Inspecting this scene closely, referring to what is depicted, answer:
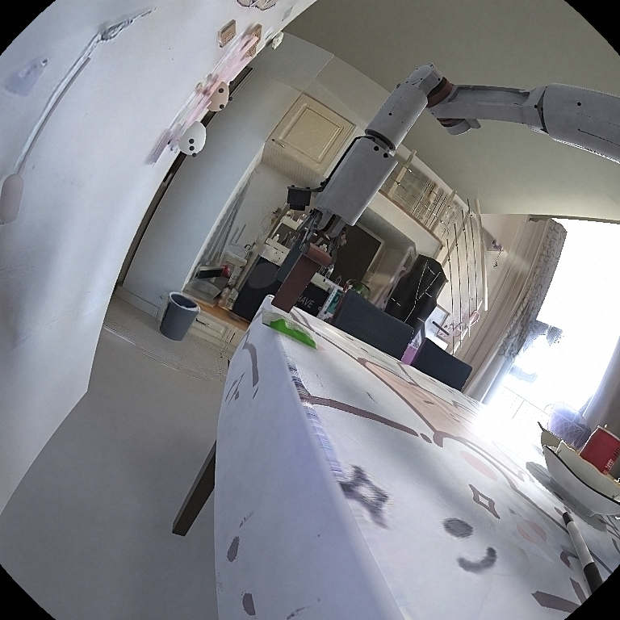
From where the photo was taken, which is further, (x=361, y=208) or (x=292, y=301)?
(x=292, y=301)

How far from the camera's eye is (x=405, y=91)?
8.58 inches

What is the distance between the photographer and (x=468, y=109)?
201 mm

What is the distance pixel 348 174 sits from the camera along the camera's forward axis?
9.19 inches

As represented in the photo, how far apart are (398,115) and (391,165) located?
6.6 cm

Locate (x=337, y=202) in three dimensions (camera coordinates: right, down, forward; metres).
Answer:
(0.026, -0.101, 0.244)

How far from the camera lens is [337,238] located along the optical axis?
0.852 feet

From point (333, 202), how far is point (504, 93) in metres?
0.217

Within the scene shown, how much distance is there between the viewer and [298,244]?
0.338 meters

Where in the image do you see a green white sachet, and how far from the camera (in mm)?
(285, 327), 299 mm

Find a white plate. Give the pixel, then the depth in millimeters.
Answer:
(562, 480), 201 millimeters

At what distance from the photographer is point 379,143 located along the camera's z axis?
0.243 m

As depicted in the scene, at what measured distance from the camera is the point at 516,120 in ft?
0.534

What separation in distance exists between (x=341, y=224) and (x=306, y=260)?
0.161 ft

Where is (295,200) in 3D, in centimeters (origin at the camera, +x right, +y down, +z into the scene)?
(-1.5, -11.2, 26.8)

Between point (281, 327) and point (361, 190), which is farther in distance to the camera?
point (281, 327)

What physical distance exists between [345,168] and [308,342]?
0.186 m

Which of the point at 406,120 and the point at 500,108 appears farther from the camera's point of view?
the point at 406,120

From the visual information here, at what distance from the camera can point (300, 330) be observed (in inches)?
12.74
